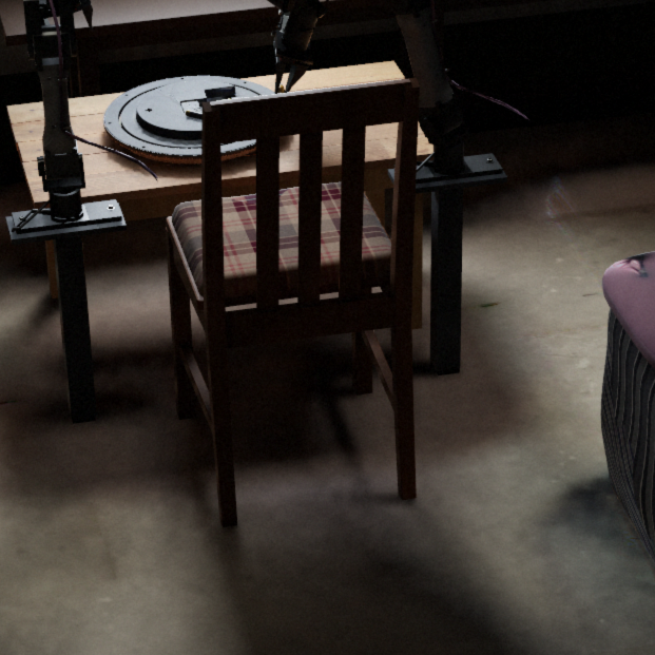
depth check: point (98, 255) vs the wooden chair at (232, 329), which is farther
point (98, 255)
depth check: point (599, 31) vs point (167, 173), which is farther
point (599, 31)
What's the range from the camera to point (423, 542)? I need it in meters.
4.41
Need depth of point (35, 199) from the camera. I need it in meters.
4.67
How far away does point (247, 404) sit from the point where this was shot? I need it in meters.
4.83
